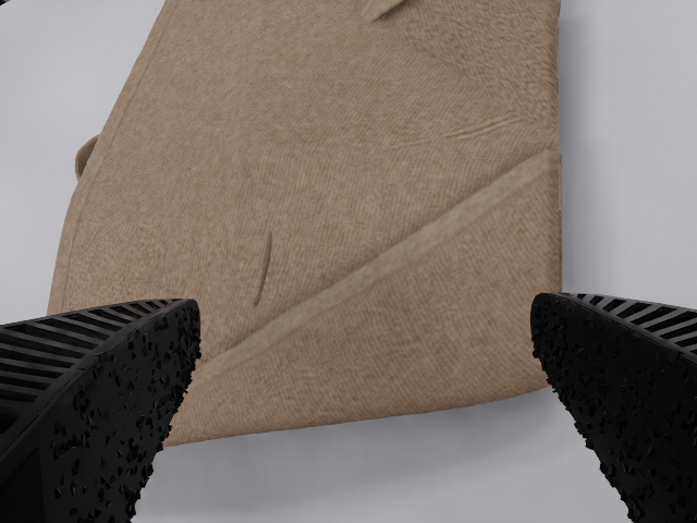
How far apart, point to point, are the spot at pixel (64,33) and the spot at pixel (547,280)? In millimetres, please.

~451 mm

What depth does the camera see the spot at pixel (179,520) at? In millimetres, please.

~358 mm

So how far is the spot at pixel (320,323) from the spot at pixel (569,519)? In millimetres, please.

~124 mm

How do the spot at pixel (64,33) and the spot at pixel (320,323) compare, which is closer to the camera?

the spot at pixel (320,323)

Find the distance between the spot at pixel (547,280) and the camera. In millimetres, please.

~279 mm

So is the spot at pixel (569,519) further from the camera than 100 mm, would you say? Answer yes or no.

yes

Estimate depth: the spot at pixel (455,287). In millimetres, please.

~286 mm

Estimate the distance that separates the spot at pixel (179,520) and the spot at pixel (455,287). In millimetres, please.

~194 mm

